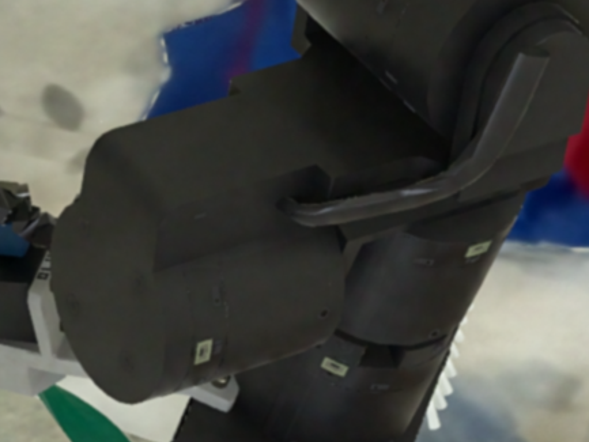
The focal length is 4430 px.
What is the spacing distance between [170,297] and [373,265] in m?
0.074

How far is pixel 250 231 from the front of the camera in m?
1.170

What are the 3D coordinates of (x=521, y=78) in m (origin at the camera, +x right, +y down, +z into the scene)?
(0.059, -0.037, 1.146)

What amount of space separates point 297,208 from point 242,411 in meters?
0.125

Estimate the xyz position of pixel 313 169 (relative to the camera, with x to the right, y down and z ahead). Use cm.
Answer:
(0.5, -1.4, 117.1)

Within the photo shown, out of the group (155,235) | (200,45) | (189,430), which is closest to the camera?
(155,235)

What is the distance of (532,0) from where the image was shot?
1158 mm

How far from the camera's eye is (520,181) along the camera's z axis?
1.187 metres

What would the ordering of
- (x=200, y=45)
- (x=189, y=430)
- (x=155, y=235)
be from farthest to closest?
(x=200, y=45), (x=189, y=430), (x=155, y=235)

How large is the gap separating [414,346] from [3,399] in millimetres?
211

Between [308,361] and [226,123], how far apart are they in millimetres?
95

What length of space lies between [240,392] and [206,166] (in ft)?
0.423

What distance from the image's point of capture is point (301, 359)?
4.088ft

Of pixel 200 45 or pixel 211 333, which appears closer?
pixel 211 333

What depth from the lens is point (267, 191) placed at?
116.5cm

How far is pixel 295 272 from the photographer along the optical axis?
1179 mm

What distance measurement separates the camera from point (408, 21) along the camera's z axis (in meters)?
1.157

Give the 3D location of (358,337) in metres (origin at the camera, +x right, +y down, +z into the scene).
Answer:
(0.018, 0.032, 1.231)

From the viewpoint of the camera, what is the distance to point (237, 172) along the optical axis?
3.814ft

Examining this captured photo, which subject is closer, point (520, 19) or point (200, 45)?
point (520, 19)

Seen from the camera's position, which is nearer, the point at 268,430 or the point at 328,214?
the point at 328,214

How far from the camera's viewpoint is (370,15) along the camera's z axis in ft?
3.834

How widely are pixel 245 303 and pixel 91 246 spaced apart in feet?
0.146
